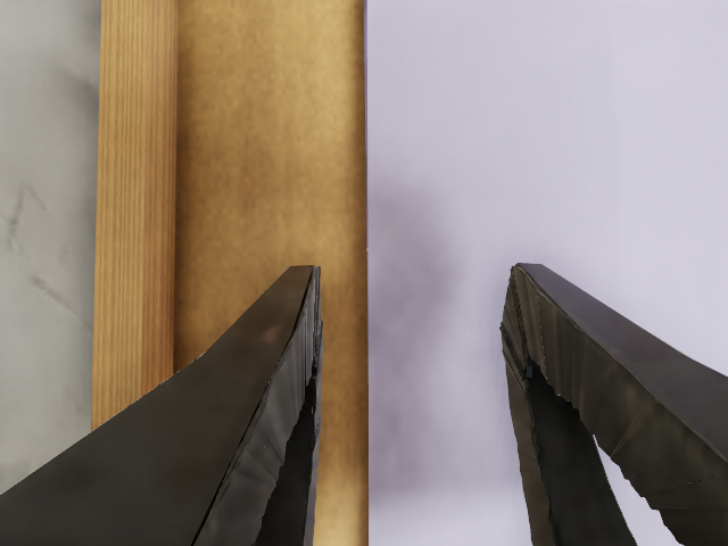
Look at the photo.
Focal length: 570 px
the wooden tray near [132, 83] offset left or right of the jaws (cm; positive means right): -4.7
the spot at pixel [416, 67] sideways correction (cm; count right as positive): 0.2
the spot at pixel [291, 68] offset from gripper (L/R) (cm; positive means right): -2.3
TCP lateral offset to the spot at pixel [610, 247] (cm; use signs: + is right): 3.9
remaining gripper advance to the wooden tray near [132, 83] (cm): 2.8
